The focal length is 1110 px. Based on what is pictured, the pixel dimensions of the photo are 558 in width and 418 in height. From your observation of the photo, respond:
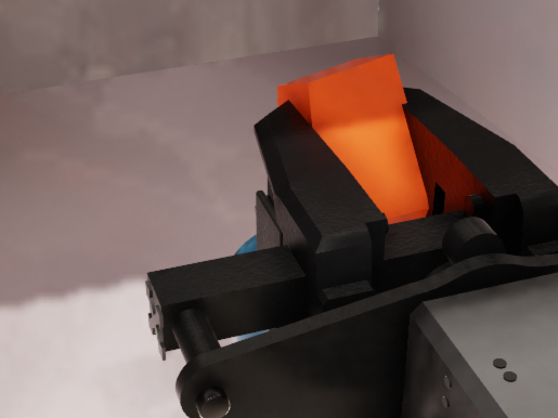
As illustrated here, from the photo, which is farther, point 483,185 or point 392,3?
point 392,3

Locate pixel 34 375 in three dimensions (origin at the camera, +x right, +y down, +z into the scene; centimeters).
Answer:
(-6.4, 4.3, 28.5)

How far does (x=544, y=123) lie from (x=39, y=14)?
206 millimetres

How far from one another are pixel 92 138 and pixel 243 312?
238 millimetres

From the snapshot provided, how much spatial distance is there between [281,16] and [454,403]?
13.40 inches

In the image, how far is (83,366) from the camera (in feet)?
0.944

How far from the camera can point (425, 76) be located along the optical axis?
0.460m

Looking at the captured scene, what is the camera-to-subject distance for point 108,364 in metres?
0.288

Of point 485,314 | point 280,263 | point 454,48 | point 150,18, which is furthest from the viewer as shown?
point 150,18

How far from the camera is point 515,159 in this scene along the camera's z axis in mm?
206

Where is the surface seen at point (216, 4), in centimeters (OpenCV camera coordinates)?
(-2.7, -8.7, 47.3)

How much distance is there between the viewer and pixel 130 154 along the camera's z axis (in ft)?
1.320

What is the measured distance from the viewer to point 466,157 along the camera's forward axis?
0.206 meters

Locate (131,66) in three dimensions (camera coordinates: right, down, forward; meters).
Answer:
(-0.063, -0.061, 0.473)

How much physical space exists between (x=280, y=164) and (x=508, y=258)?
4.7 centimetres

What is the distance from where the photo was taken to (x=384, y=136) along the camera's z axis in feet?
0.730

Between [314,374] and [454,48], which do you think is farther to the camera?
[454,48]

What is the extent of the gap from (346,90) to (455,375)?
0.077 m

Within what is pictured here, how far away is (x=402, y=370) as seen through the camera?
0.185m

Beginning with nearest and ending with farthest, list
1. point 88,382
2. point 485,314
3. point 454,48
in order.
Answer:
point 485,314 < point 88,382 < point 454,48

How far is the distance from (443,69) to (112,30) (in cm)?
13.8

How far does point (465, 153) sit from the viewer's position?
208mm
